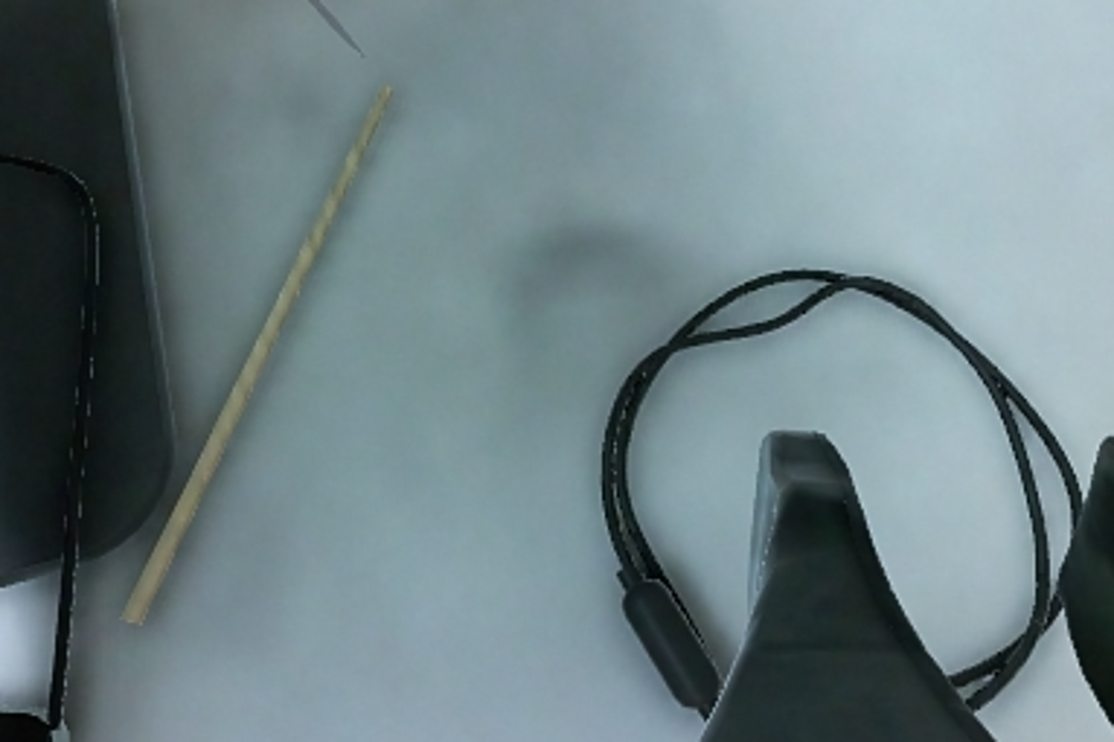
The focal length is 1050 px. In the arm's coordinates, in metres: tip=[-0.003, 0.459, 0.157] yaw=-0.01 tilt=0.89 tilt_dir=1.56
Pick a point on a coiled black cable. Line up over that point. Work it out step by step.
Coiled black cable: at (679, 638)
Spot straight below the gripper: (720, 678)
Error right in the image ≈ -0.012 m
Error up in the image ≈ 0.009 m
Image right, in the arm's axes = (cos(yaw), sin(yaw)) = (cos(-0.01), sin(-0.01)) = (1.000, -0.010)
Image up, in the arm's axes = (-sin(yaw), cos(yaw)) = (0.010, 1.000)
Move = error right * image right + error up * image up = -0.012 * (1.000, -0.010) + 0.009 * (0.010, 1.000) = (-0.012, 0.009) m
Target = tip + move = (-0.003, 0.459) + (-0.012, 0.009) = (-0.015, 0.468) m
Length of the move = sqrt((-0.012)^2 + 0.009^2) = 0.015 m
Lined up already (within 0.02 m)? 0.015 < 0.02, so yes
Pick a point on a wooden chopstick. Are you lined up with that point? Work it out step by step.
Wooden chopstick: at (202, 475)
Spot straight below the gripper: (720, 678)
Error right in the image ≈ -0.148 m
Error up in the image ≈ 0.052 m
Image right, in the arm's axes = (cos(yaw), sin(yaw)) = (cos(-0.01), sin(-0.01)) = (1.000, -0.010)
Image up, in the arm's axes = (-sin(yaw), cos(yaw)) = (0.010, 1.000)
Move = error right * image right + error up * image up = -0.148 * (1.000, -0.010) + 0.052 * (0.010, 1.000) = (-0.147, 0.053) m
Target = tip + move = (-0.003, 0.459) + (-0.147, 0.053) = (-0.150, 0.512) m
Length of the move = sqrt((-0.147)^2 + 0.053^2) = 0.156 m
Lined up (within 0.02 m)? 0.156 >= 0.02, so no
